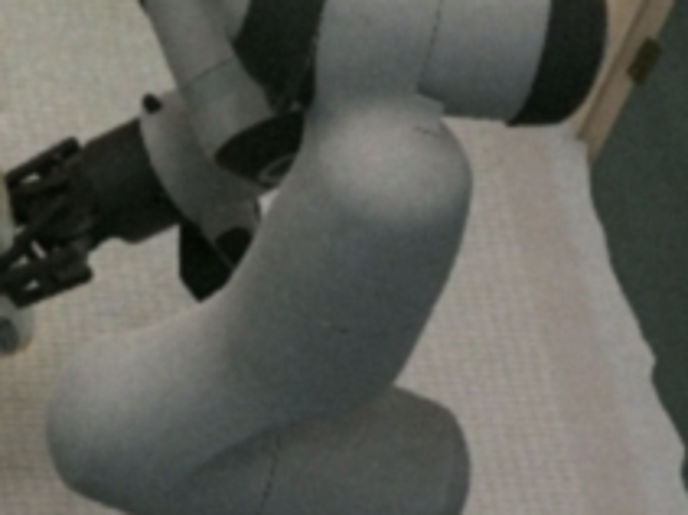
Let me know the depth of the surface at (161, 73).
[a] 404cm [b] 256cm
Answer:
a
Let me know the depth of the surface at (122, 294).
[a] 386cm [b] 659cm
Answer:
a
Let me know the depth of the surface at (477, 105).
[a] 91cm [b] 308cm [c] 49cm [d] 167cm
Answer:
b
